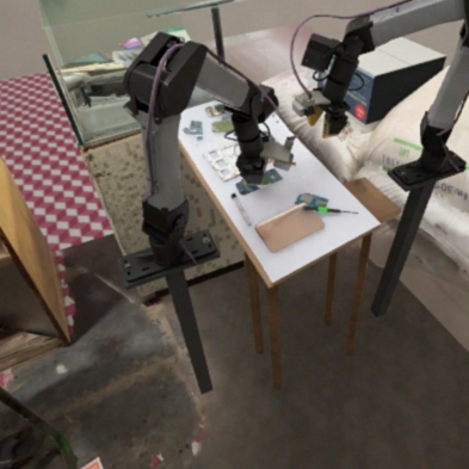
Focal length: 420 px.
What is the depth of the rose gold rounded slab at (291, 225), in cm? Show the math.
Real span ≈ 15.3 cm
Edges: (262, 240), (316, 213)
Span in the image = √((316 - 262)² + (240 - 213)²) = 60 px
Depth = focal length · real span / span in the image = 420 · 15.3 / 60 = 107.1 cm
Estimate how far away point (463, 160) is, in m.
1.130
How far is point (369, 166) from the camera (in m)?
1.582
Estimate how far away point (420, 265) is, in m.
1.414
